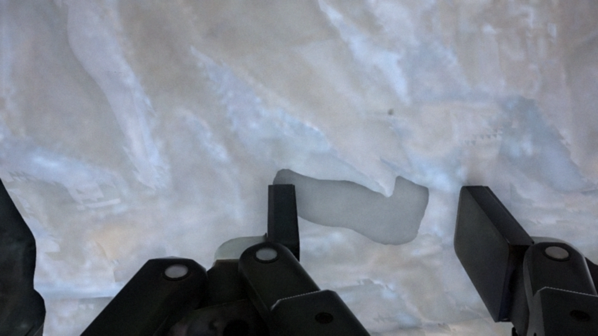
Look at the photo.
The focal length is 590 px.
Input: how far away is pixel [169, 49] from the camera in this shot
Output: 5.7 in
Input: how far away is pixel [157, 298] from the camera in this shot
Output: 4.3 in
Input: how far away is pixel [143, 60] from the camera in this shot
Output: 5.6 in
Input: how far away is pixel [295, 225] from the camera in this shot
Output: 5.6 in
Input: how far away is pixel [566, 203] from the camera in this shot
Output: 6.7 in
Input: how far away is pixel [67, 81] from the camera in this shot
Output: 5.7 in
